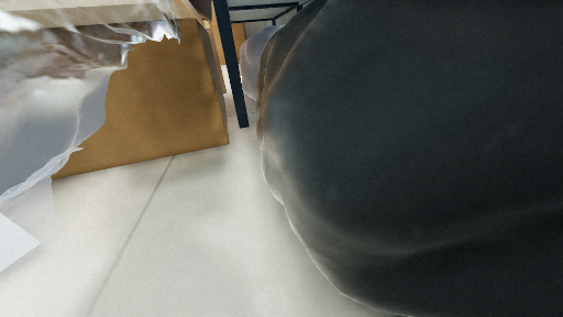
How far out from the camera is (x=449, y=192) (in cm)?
5.3

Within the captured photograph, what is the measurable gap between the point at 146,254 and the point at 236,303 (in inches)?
4.51

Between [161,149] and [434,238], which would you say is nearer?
[434,238]

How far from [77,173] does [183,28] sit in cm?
32.0

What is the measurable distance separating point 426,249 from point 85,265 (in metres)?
0.293

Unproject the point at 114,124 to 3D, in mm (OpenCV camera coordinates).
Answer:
(-283, -57, 317)

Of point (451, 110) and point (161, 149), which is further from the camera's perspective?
point (161, 149)

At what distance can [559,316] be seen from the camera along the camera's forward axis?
0.215 feet

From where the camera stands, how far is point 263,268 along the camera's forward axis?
17.4cm

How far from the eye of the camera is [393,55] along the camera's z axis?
6.4cm

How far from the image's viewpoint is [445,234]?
0.064 m

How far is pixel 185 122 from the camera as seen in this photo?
34.6 cm

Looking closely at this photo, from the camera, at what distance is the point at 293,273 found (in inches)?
6.59

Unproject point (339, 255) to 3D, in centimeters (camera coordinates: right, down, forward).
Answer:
(3.1, 5.1, 9.8)

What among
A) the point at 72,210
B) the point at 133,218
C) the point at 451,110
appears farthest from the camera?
the point at 72,210

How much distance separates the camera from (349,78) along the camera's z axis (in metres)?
0.080

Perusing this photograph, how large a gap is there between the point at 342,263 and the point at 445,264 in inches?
1.75

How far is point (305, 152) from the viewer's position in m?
0.087

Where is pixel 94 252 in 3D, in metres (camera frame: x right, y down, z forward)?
(-0.204, 0.102, 0.202)

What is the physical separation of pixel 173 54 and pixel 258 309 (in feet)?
1.151

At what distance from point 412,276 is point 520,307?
3.4cm

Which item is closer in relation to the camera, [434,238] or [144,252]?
[434,238]

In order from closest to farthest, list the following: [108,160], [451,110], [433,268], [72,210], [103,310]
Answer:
[451,110], [433,268], [103,310], [72,210], [108,160]
